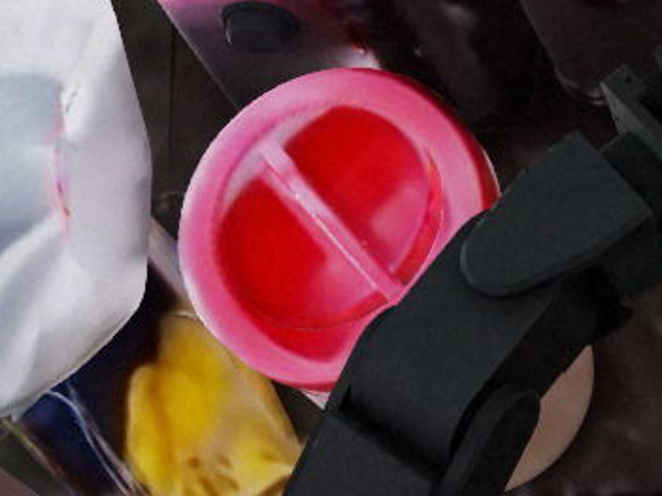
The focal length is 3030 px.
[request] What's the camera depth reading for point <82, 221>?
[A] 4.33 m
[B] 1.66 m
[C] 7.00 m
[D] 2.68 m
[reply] [B] 1.66 m
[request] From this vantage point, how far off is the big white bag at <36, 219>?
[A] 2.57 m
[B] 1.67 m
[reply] [B] 1.67 m
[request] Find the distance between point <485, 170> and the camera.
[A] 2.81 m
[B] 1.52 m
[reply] [B] 1.52 m
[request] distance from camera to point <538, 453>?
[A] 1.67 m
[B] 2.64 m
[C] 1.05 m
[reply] [A] 1.67 m
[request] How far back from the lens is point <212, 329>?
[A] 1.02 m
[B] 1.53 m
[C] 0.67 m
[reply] [B] 1.53 m
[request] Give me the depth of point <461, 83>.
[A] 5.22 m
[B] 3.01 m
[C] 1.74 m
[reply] [C] 1.74 m
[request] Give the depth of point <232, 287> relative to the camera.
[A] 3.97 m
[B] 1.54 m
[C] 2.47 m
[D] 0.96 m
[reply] [B] 1.54 m
